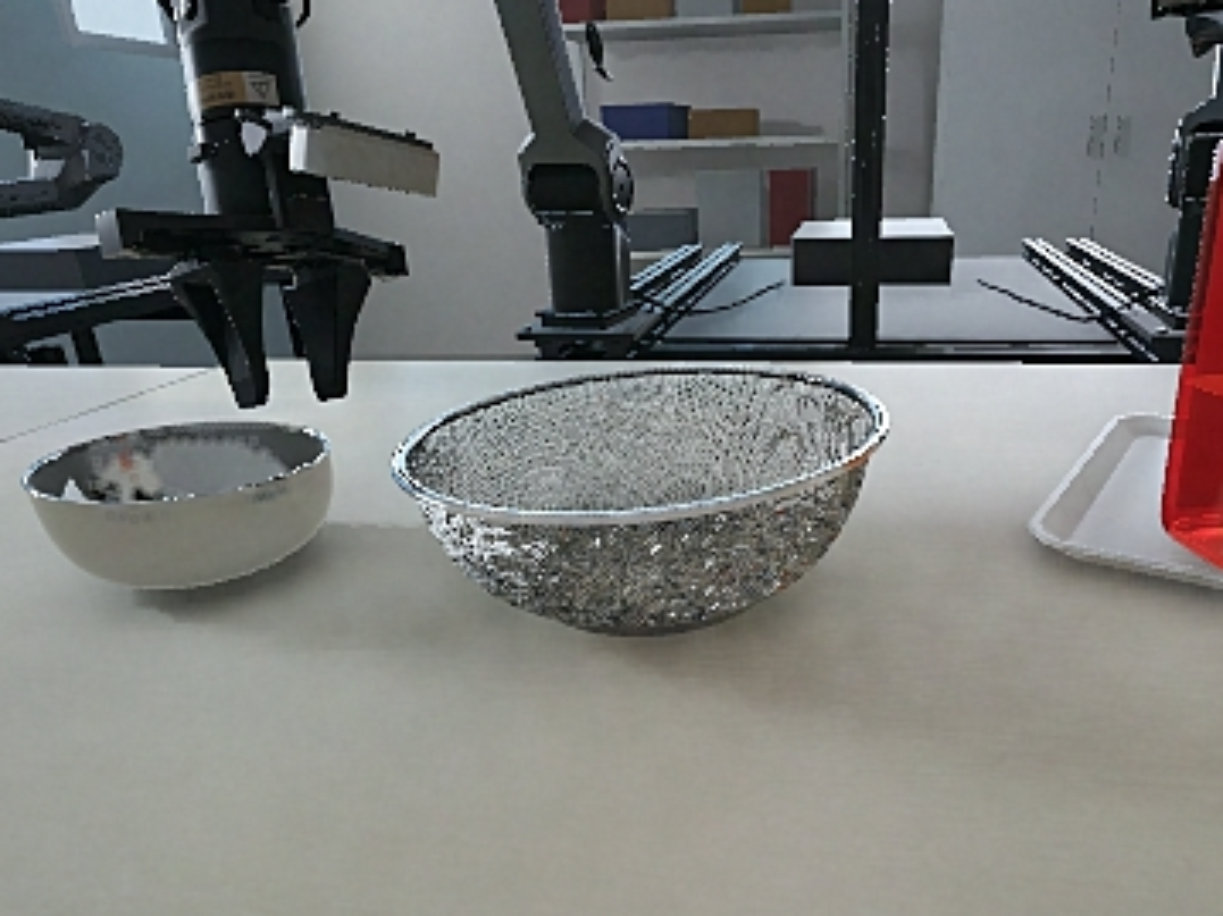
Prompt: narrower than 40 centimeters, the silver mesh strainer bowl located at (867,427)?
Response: Yes.

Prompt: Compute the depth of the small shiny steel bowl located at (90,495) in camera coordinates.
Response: 46.0 centimeters.

